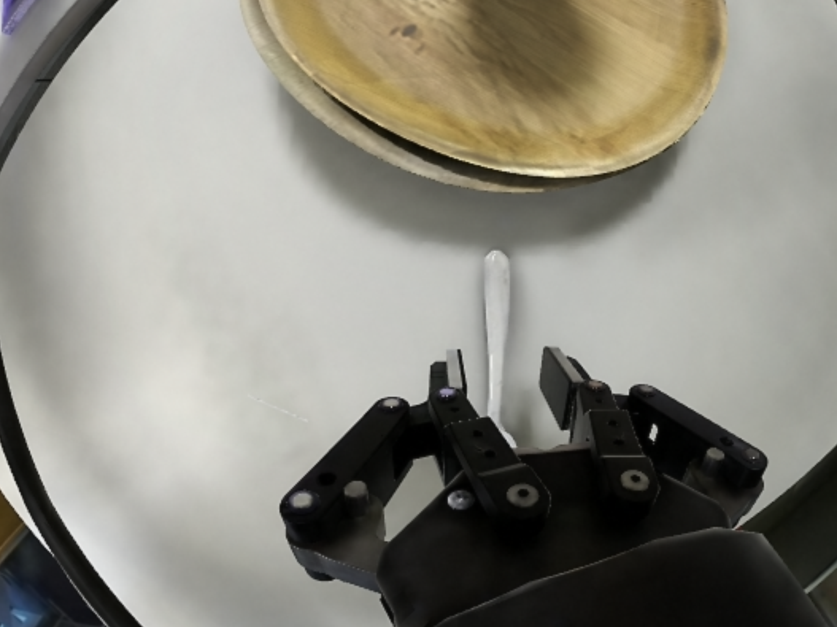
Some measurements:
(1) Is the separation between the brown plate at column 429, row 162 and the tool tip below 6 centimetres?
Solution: No
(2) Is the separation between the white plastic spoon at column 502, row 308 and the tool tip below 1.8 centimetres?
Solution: No
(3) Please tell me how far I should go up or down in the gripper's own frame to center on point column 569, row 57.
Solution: Up by 15.0 centimetres
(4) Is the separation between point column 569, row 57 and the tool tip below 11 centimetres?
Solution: No
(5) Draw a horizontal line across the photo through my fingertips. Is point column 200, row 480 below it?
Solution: Yes
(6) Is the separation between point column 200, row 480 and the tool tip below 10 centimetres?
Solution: No
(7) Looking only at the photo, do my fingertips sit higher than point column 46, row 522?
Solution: Yes
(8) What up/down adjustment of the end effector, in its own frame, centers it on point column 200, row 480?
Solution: Down by 14.6 centimetres
